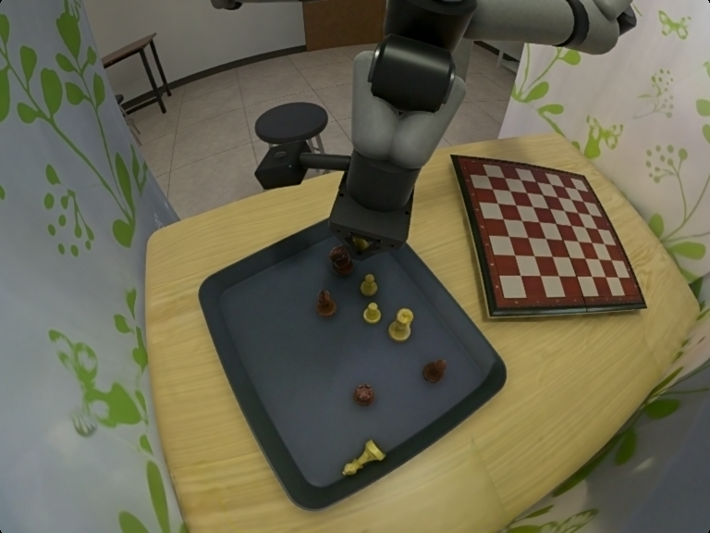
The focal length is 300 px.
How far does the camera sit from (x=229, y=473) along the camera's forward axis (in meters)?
0.275

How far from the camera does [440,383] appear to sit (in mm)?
334

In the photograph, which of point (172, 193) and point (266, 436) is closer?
point (266, 436)

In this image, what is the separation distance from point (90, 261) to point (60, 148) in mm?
153

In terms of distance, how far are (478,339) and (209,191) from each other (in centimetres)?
168.5

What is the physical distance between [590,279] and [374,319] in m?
0.345

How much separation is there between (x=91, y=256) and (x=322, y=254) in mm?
323

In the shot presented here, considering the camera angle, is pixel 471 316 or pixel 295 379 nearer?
pixel 295 379

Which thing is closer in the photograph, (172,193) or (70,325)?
(70,325)

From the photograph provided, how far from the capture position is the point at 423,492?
26.6 cm

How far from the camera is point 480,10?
0.520 ft

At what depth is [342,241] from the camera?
0.986 feet

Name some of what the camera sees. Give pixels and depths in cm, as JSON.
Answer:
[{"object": "chessboard", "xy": [520, 241], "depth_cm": 41.5}]

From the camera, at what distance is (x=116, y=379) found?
25.4cm

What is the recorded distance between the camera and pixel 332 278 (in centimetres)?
41.3

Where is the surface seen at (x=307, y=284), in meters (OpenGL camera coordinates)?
(-0.064, -0.024, -0.408)

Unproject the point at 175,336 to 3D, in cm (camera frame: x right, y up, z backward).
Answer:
(-25.1, -9.7, -36.7)

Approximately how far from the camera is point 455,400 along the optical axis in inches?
12.68
